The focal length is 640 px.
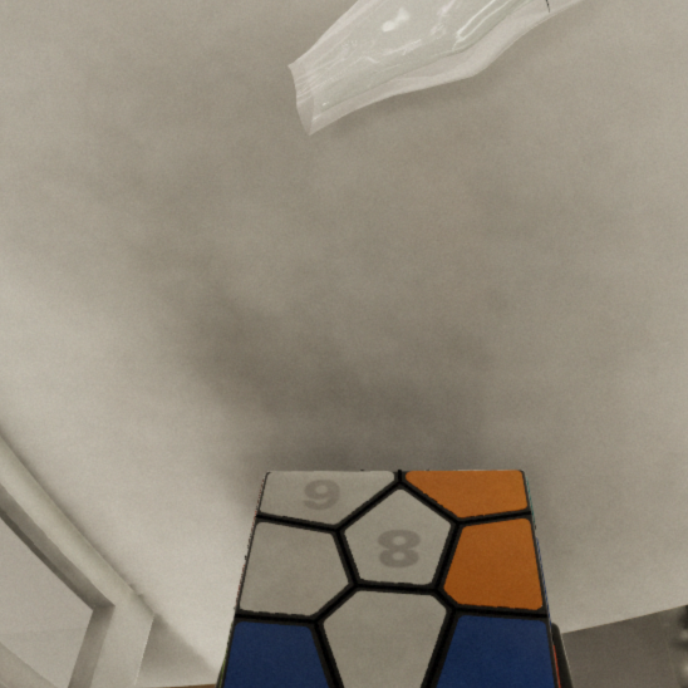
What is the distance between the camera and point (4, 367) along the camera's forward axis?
173 millimetres

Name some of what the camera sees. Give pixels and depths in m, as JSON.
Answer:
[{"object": "puzzle cube", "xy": [333, 632], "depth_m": 0.103}]

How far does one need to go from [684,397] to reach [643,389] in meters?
0.013

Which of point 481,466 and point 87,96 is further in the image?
point 481,466

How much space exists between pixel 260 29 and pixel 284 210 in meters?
0.041

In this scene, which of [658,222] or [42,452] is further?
[42,452]

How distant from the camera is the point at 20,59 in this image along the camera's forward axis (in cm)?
12.5

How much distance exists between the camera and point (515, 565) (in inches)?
4.35

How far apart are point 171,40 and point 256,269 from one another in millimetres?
56

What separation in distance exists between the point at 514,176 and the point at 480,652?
95mm

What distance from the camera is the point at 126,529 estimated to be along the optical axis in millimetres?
208

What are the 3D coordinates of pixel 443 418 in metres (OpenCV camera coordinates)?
(0.027, 0.020, 0.170)

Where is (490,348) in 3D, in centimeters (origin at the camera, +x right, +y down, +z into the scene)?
(3.6, 0.1, 15.6)

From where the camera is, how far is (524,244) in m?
0.140

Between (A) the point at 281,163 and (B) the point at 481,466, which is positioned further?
(B) the point at 481,466

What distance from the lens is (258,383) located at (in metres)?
0.169

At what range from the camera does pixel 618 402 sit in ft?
0.528

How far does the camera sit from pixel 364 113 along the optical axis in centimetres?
12.8
